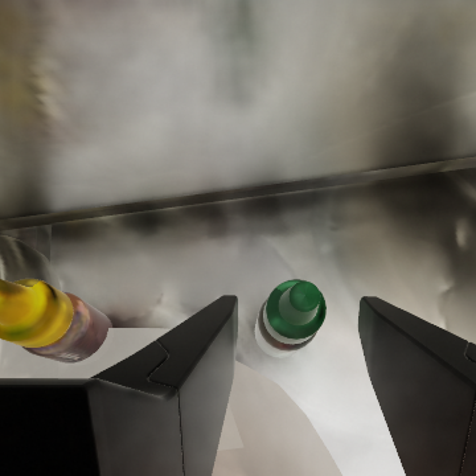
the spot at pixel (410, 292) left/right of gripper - Right.
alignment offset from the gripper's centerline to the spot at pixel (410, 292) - 5.9 cm right, 2.7 cm down.
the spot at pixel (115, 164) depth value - 13.2 cm.
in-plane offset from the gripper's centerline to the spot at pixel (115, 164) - 6.0 cm left, 3.7 cm up.
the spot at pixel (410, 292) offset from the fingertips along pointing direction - 6.9 cm.
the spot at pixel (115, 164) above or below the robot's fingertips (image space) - Above.
